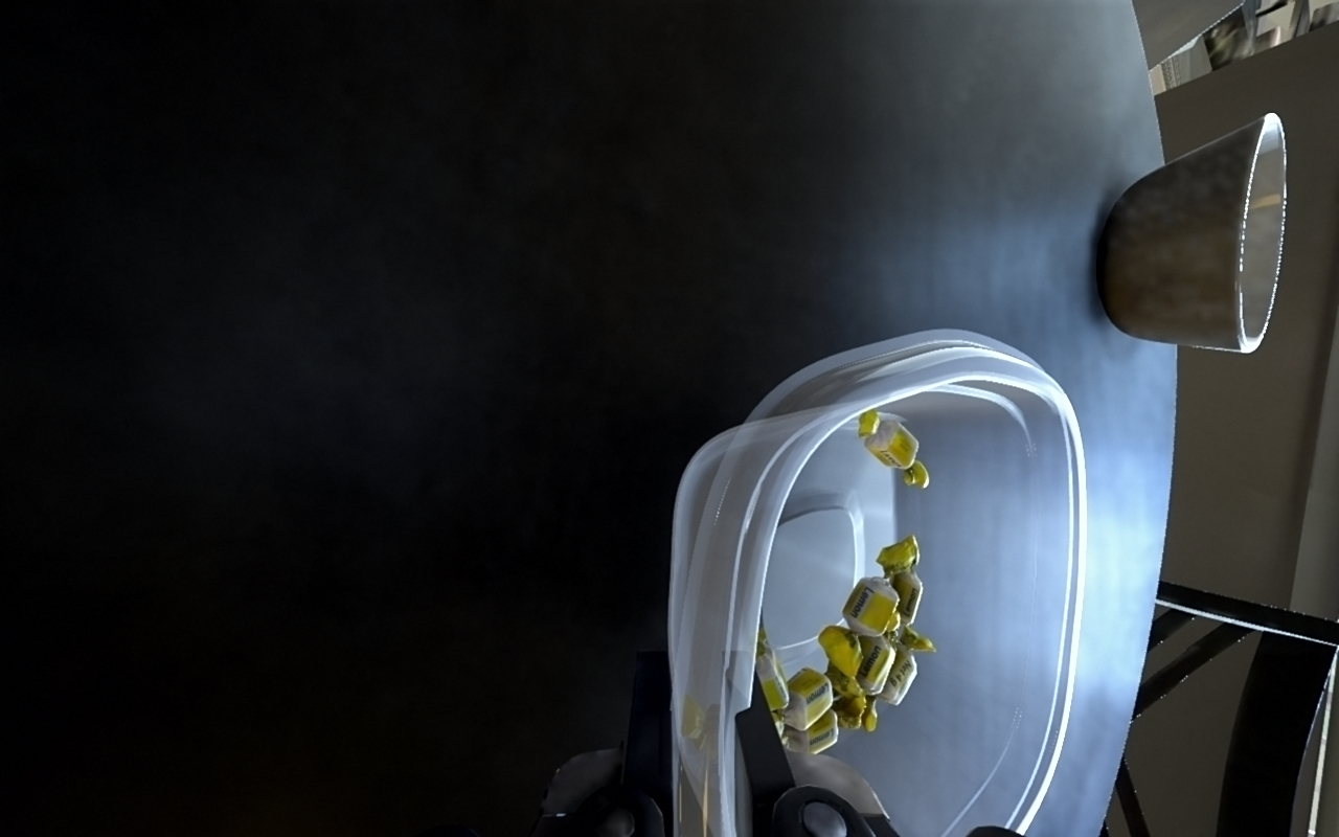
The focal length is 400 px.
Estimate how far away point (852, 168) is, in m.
0.191
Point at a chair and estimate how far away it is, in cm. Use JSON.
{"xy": [1295, 649], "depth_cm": 48.5}
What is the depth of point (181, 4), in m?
0.087
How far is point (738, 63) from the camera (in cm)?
15.6
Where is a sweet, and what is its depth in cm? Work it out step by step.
Position in the image: (868, 620)
Endpoints: (832, 662), (909, 544)
Apparent span = √((909 - 832)² + (662 - 544)²) = 141 px
True span ≈ 5.9 cm
Depth = focal length × true span / apparent span = 400 × 5.9 / 141 = 16.7 cm
